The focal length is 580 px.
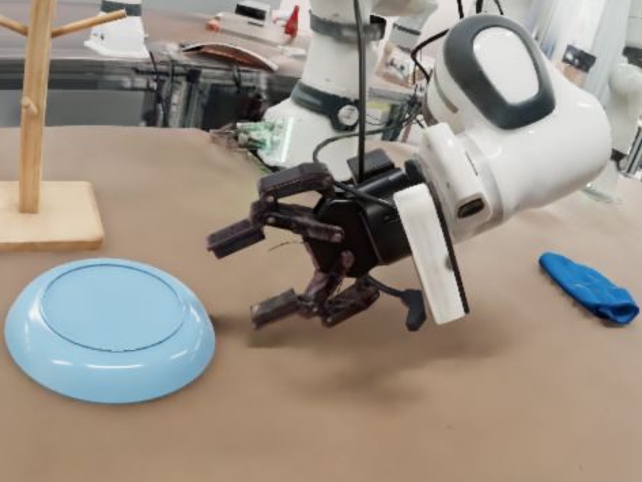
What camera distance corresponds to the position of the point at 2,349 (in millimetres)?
431

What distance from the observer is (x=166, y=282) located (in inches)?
20.96

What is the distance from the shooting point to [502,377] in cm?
60.0

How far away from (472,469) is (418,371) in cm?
13.0

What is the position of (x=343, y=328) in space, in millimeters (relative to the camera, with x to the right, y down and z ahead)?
(24, 92, 601)

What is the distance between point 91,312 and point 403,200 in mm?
278

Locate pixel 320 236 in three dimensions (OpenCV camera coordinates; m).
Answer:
(-0.001, -0.004, 0.474)

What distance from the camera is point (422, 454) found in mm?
464

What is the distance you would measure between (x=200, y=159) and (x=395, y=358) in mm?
503

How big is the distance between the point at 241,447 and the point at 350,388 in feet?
0.439

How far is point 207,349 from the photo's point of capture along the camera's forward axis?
0.492m

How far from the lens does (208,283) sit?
607mm

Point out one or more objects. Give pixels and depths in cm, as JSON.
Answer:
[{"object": "blue cloth", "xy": [592, 287], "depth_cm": 84.1}, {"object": "light wooden mug rack", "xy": [2, 211], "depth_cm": 59.8}]

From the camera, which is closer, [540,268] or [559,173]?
[559,173]

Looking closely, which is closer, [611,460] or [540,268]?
[611,460]

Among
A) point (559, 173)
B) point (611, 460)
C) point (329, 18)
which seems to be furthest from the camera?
point (329, 18)

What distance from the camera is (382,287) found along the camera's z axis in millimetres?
490

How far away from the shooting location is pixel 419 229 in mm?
400
